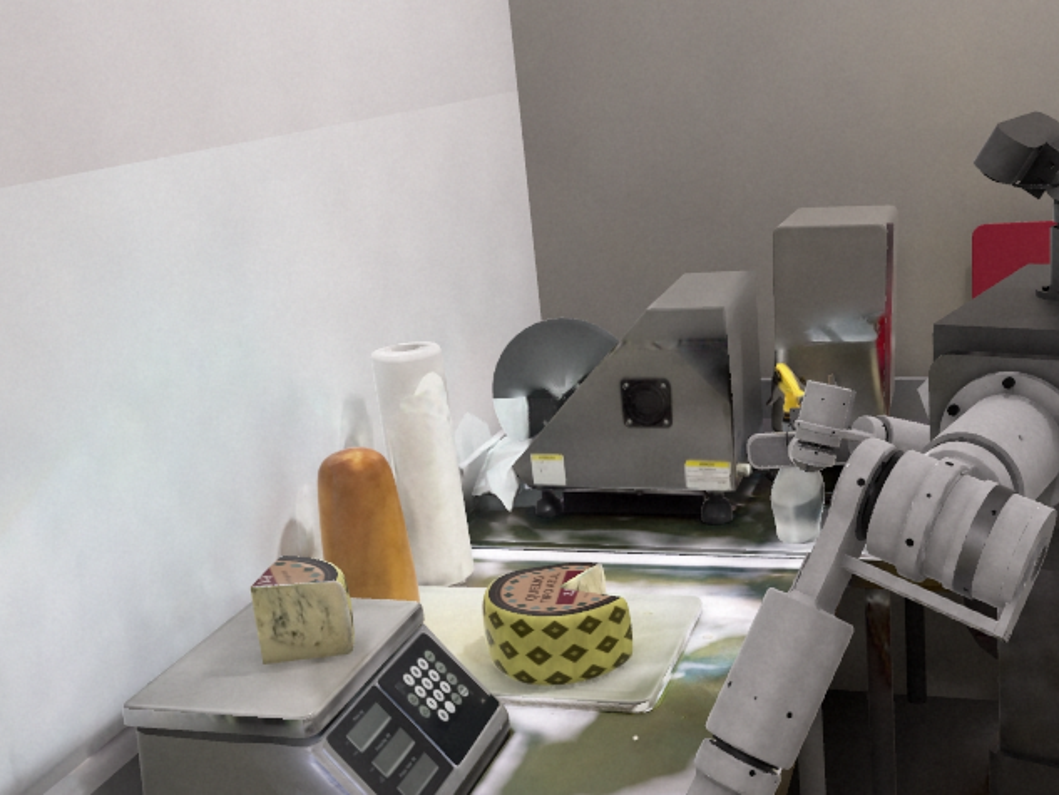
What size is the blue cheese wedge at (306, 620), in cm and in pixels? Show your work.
Real span ≈ 10.3 cm
Endpoints: (256, 626), (349, 615)
Span in pixels = sqrt((349 - 256)^2 + (626 - 615)^2) = 94 px
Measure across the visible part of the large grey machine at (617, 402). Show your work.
Real span ≈ 47.7 cm
Endpoints: (495, 409), (761, 395)
Span in pixels = sqrt((761 - 495)^2 + (409 - 395)^2) = 266 px
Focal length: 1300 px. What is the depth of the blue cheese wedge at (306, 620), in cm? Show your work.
Depth = focal length * real span / span in pixels = 1300 * 10.3 / 94 = 142.4 cm
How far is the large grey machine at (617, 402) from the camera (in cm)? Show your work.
Depth = focal length * real span / span in pixels = 1300 * 47.7 / 266 = 233.1 cm
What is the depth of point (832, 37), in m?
2.48
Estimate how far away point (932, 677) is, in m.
2.78
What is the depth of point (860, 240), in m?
2.06
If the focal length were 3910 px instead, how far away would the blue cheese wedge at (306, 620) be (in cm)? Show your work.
Depth = focal length * real span / span in pixels = 3910 * 10.3 / 94 = 428.4 cm
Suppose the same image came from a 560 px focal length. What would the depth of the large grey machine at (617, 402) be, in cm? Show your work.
Depth = focal length * real span / span in pixels = 560 * 47.7 / 266 = 100.4 cm
